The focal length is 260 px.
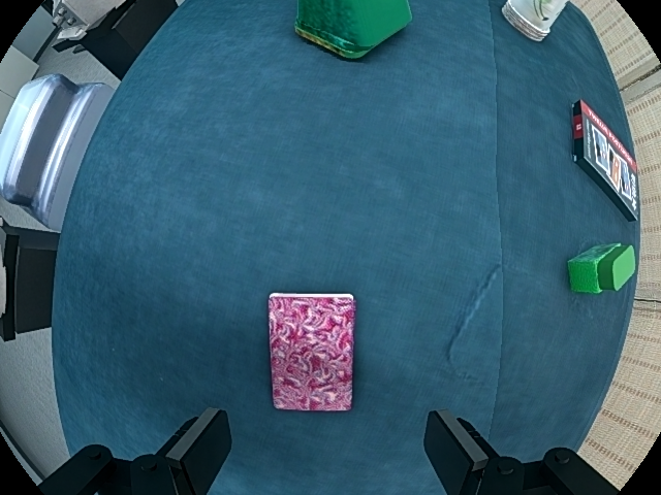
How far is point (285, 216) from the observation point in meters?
0.179

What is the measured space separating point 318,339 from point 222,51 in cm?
27.2

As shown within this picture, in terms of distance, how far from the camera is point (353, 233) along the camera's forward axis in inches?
7.02

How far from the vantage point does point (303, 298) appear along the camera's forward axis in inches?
6.66

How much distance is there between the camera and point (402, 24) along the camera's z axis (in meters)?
0.167

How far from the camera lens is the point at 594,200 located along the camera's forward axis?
182 millimetres

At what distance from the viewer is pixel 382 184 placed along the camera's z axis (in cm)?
18.1

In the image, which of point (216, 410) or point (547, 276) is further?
point (547, 276)

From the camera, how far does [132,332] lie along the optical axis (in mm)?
172

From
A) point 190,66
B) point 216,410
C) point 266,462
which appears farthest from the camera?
point 190,66

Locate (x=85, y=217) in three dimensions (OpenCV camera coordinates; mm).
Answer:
(-246, -31, 178)

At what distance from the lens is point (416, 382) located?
172 millimetres

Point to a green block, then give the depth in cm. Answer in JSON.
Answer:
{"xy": [584, 274], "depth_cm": 15.7}

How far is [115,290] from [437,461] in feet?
0.845

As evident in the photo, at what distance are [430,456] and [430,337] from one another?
4.19 inches

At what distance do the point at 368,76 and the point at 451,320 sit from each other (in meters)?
0.207

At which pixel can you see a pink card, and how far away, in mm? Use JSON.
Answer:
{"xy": [296, 355], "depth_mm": 167}

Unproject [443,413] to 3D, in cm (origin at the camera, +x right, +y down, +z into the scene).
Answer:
(4.3, 6.3, 7.9)

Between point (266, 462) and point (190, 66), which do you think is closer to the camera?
point (266, 462)
